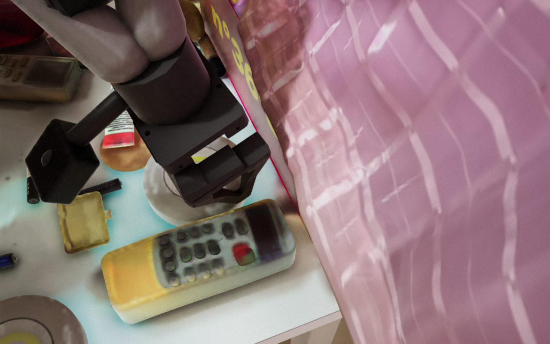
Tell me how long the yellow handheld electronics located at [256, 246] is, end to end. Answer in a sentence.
The overall length of the yellow handheld electronics located at [256, 246] works out to 14.0 cm.
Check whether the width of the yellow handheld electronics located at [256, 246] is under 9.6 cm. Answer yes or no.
yes
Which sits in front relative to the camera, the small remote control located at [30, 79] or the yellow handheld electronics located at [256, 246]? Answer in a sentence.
Of the two, the small remote control located at [30, 79] and the yellow handheld electronics located at [256, 246], the one nearest the camera is the yellow handheld electronics.
